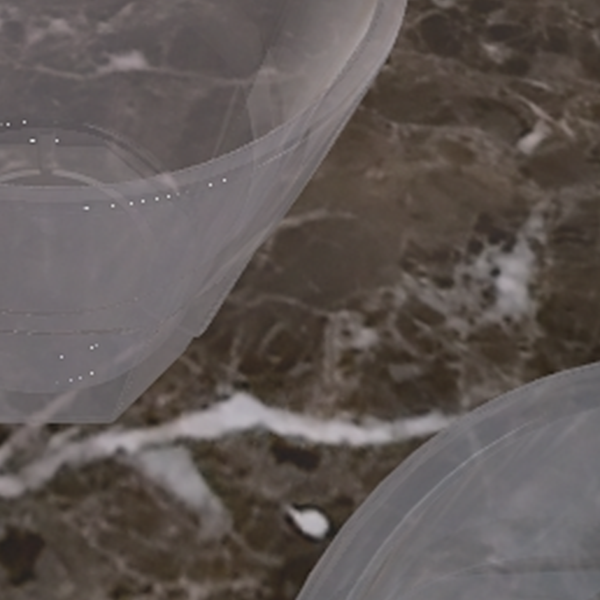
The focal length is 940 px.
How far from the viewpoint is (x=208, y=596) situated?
0.160 metres

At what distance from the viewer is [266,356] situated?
7.16 inches

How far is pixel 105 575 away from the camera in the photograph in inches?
6.19

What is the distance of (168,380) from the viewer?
0.574ft

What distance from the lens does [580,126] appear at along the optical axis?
22.7 cm

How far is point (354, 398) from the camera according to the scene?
183mm

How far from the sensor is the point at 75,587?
155 mm

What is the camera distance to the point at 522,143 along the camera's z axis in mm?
221

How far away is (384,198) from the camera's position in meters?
0.205
